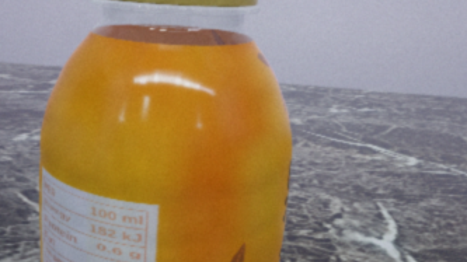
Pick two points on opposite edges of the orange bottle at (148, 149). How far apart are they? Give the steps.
True size ≈ 5.8 cm
Opposite edges: (41, 149), (291, 149)
Size in pixels = 291 − 41 = 250 px
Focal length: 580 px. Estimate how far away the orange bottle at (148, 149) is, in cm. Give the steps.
Distance from the camera = focal length × true size ÷ size in pixels = 580 × 5.8 ÷ 250 = 13.5 cm
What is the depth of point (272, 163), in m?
0.130
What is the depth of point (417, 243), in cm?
24.5
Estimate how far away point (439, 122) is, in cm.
45.1
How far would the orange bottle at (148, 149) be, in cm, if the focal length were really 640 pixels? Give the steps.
Distance from the camera = focal length × true size ÷ size in pixels = 640 × 5.8 ÷ 250 = 14.8 cm
